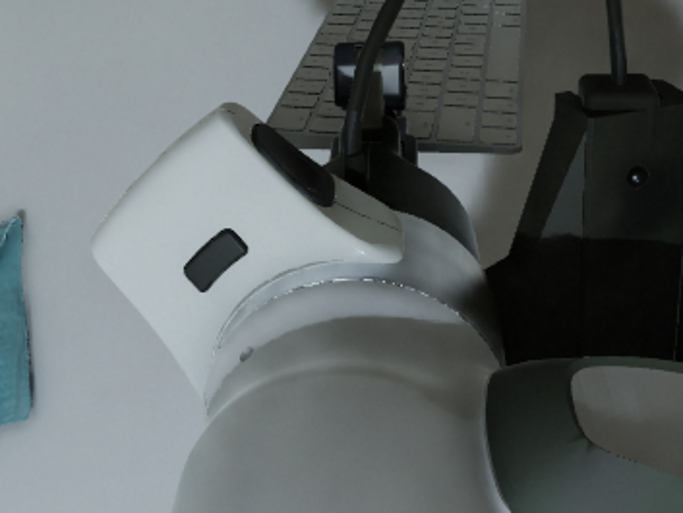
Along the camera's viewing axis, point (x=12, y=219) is 28.9 inches out.
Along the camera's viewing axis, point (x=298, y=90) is 22.1 inches out.
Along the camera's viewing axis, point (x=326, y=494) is 9.8 inches out.
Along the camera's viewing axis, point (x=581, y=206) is 13.9 inches out.
